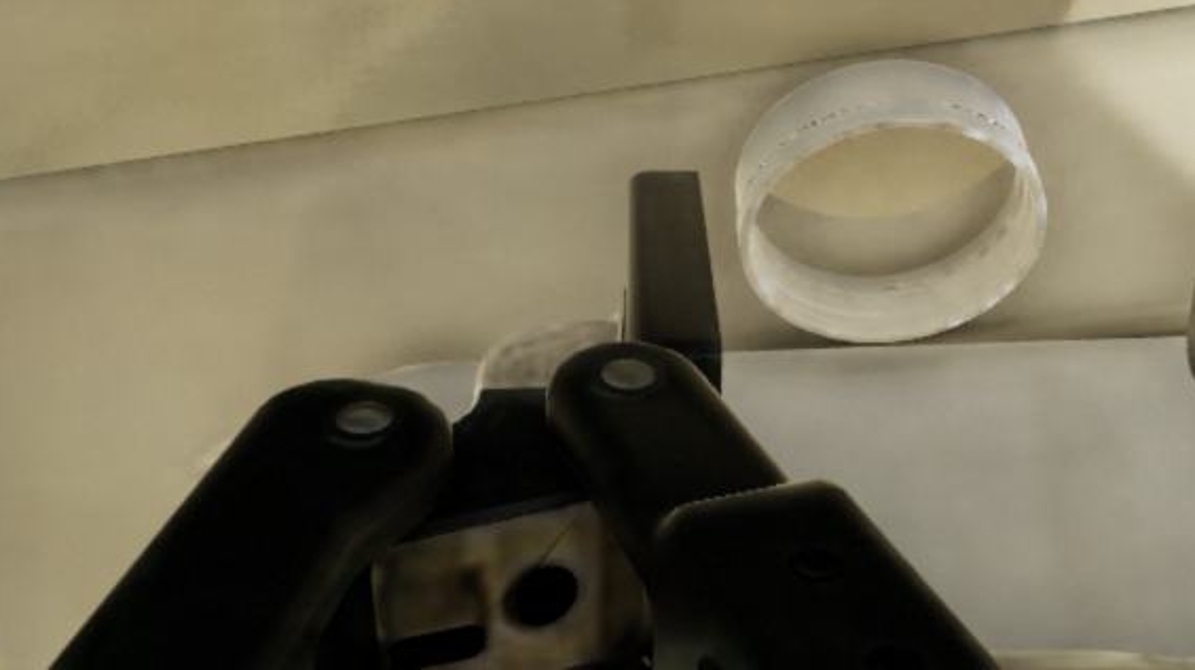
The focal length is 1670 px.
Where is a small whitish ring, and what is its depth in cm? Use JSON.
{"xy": [929, 142], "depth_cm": 18.7}
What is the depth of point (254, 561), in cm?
9.9
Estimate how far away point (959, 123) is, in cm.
17.2
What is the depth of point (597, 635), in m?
0.121
